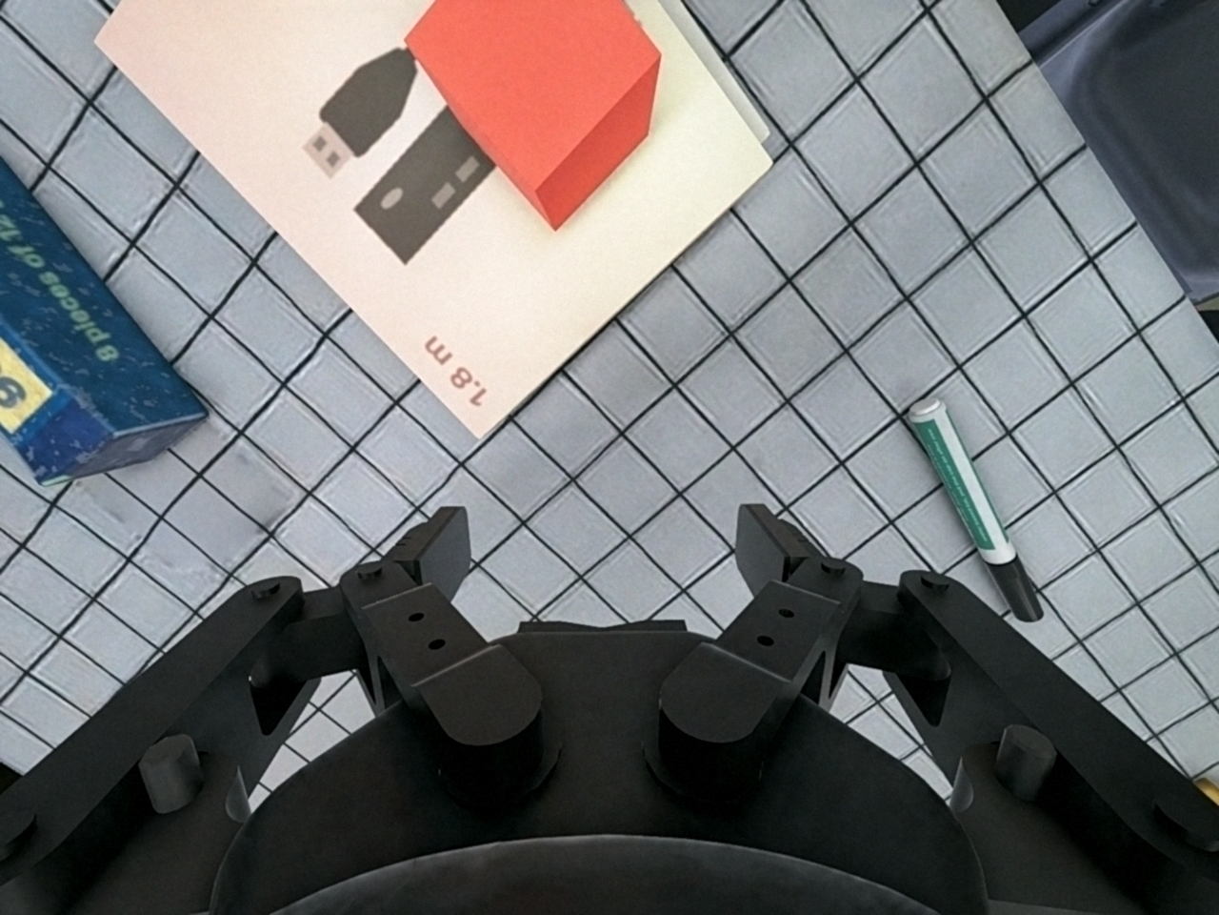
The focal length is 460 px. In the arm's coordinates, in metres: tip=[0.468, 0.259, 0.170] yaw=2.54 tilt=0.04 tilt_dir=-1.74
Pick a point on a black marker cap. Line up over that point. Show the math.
Black marker cap: at (1020, 594)
Spot straight below the gripper: (607, 453)
Error right in the image ≈ 0.229 m
Error up in the image ≈ -0.078 m
Image right, in the arm's axes = (cos(yaw), sin(yaw)) = (cos(2.54), sin(2.54)) = (-0.824, 0.566)
Image up, in the arm's axes = (-sin(yaw), cos(yaw)) = (-0.566, -0.824)
Move = error right × image right + error up × image up = 0.229 × (-0.824, 0.566) + (-0.078) × (-0.566, -0.824) = (-0.145, 0.194) m
Goal = tip + move = (0.468, 0.259) + (-0.145, 0.194) = (0.323, 0.453) m
Length of the move = √((-0.145)² + 0.194²) = 0.242 m
Lined up before the move (within 0.02 m)? 0.242 ≥ 0.02, so no
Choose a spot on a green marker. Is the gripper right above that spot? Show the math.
Green marker: at (938, 436)
Spot straight below the gripper: (607, 453)
Error right in the image ≈ 0.169 m
Error up in the image ≈ 0.012 m
Image right, in the arm's axes = (cos(yaw), sin(yaw)) = (cos(2.54), sin(2.54)) = (-0.824, 0.566)
Image up, in the arm's axes = (-sin(yaw), cos(yaw)) = (-0.566, -0.824)
Move = error right × image right + error up × image up = 0.169 × (-0.824, 0.566) + 0.012 × (-0.566, -0.824) = (-0.146, 0.086) m
Goal = tip + move = (0.468, 0.259) + (-0.146, 0.086) = (0.322, 0.345) m
Length of the move = √((-0.146)² + 0.086²) = 0.169 m
Lined up (within 0.02 m)? 0.169 ≥ 0.02, so no
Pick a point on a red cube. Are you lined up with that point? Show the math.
Red cube: at (499, 57)
Spot straight below the gripper: (607, 453)
Error right in the image ≈ -0.026 m
Error up in the image ≈ 0.134 m
Image right, in the arm's axes = (cos(yaw), sin(yaw)) = (cos(2.54), sin(2.54)) = (-0.824, 0.566)
Image up, in the arm's axes = (-sin(yaw), cos(yaw)) = (-0.566, -0.824)
Move = error right × image right + error up × image up = -0.026 × (-0.824, 0.566) + 0.134 × (-0.566, -0.824) = (-0.054, -0.125) m
Goal = tip + move = (0.468, 0.259) + (-0.054, -0.125) = (0.414, 0.134) m
Length of the move = √((-0.054)² + (-0.125)²) = 0.136 m
Lined up (within 0.02 m)? 0.136 ≥ 0.02, so no
